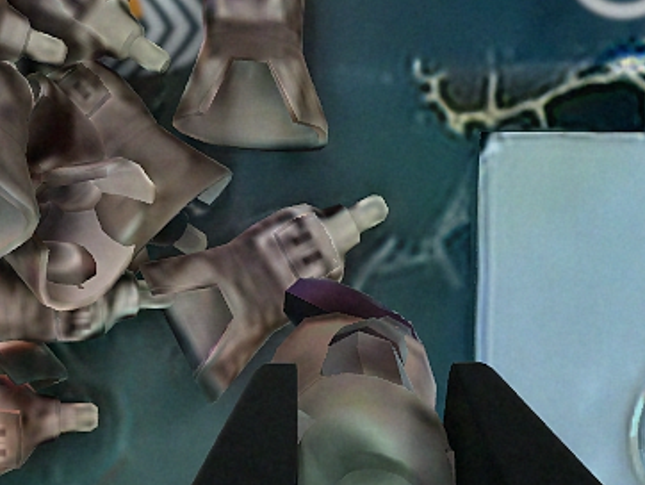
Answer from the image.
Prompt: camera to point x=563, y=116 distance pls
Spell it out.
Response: Two hundred thirty-two millimetres.

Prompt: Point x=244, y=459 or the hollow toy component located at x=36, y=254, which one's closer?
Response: Point x=244, y=459.

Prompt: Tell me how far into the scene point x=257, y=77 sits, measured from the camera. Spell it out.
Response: Two hundred twenty-eight millimetres.

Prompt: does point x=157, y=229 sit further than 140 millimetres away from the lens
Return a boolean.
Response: True

